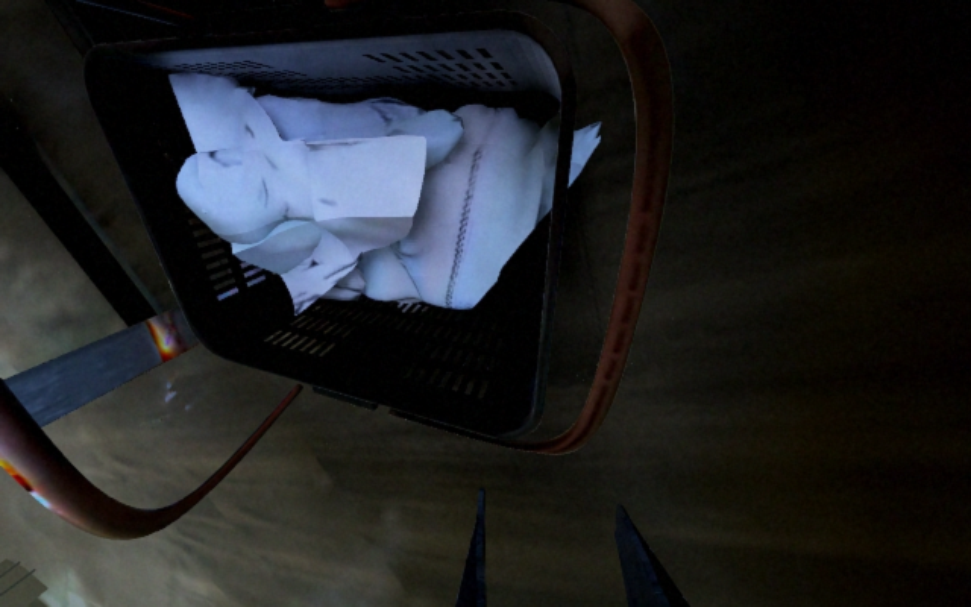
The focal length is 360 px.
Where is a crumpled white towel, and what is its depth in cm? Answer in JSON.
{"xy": [331, 187], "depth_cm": 28.4}
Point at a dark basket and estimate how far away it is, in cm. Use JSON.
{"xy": [261, 40], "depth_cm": 19.4}
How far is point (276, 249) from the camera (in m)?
0.328
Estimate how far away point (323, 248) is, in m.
0.334
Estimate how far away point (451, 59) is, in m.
0.213
